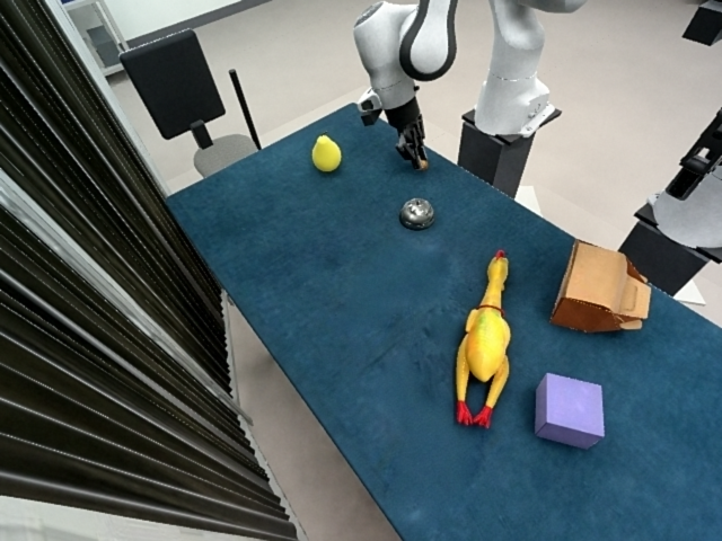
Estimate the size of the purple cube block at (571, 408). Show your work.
True span ≈ 9.4 cm
Edge pixels: (563, 442), (578, 380)
Span in pixels = √((578 − 563)² + (442 − 380)²) = 64 px
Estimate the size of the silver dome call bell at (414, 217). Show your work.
True span ≈ 7.1 cm
Edge pixels: (405, 227), (429, 204)
Span in pixels = √((429 − 405)² + (227 − 204)²) = 33 px
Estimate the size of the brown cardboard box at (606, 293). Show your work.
True span ≈ 14.6 cm
Edge pixels: (563, 280), (648, 307)
Span in pixels = √((648 − 563)² + (307 − 280)²) = 89 px
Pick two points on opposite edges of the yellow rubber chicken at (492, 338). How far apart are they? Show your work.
True span ≈ 7.3 cm
Edge pixels: (463, 338), (509, 339)
Span in pixels = √((509 − 463)² + (339 − 338)²) = 46 px
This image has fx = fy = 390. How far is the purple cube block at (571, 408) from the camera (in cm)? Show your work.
Distance from the camera = focal length × true span / span in pixels = 390 × 9.4 / 64 = 57.3 cm
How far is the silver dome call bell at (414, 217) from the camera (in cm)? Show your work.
Distance from the camera = focal length × true span / span in pixels = 390 × 7.1 / 33 = 83.9 cm
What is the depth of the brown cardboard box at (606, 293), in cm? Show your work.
Distance from the camera = focal length × true span / span in pixels = 390 × 14.6 / 89 = 64.0 cm
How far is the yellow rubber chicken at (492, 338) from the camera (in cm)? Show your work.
Distance from the camera = focal length × true span / span in pixels = 390 × 7.3 / 46 = 61.9 cm
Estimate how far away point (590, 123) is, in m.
2.191
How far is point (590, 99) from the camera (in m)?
2.328
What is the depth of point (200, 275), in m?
1.307
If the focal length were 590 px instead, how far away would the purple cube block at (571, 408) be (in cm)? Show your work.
Distance from the camera = focal length × true span / span in pixels = 590 × 9.4 / 64 = 86.7 cm
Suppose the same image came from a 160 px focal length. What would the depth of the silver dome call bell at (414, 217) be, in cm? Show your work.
Distance from the camera = focal length × true span / span in pixels = 160 × 7.1 / 33 = 34.4 cm
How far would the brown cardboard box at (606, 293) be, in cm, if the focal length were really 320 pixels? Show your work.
Distance from the camera = focal length × true span / span in pixels = 320 × 14.6 / 89 = 52.5 cm
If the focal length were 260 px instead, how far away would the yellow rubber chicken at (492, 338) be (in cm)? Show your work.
Distance from the camera = focal length × true span / span in pixels = 260 × 7.3 / 46 = 41.3 cm
